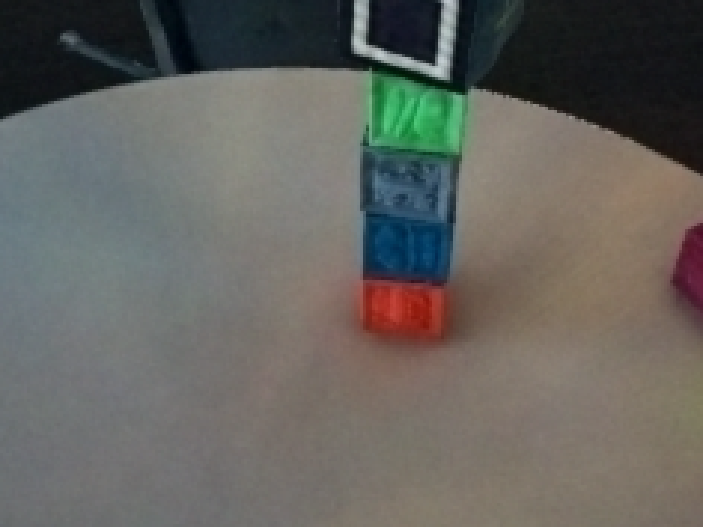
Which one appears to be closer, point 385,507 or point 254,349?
point 385,507

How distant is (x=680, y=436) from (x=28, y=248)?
0.473 metres

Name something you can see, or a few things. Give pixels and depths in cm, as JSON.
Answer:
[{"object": "grey block", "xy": [427, 192], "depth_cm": 64.8}, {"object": "dark blue block", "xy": [394, 257], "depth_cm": 69.4}, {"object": "red orange block", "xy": [427, 317], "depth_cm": 73.0}]

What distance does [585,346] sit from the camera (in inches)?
29.16

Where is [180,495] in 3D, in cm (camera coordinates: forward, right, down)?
(66.4, -10.4, 14.1)

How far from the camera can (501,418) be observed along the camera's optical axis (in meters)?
0.702

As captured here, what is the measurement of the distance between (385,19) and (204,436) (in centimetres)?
29.3

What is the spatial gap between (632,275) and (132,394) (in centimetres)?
35.8

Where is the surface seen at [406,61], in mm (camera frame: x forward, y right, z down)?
(572, 29, -107)

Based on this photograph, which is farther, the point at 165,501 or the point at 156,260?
the point at 156,260

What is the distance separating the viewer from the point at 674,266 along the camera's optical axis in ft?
2.588

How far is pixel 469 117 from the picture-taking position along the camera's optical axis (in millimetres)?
901

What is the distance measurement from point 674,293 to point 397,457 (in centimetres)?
23.6

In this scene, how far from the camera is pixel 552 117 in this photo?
90.0 cm

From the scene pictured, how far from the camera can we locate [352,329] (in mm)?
751

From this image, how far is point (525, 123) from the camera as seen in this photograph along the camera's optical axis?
89.5 centimetres

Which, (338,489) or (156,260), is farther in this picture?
(156,260)

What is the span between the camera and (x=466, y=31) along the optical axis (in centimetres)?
54.2
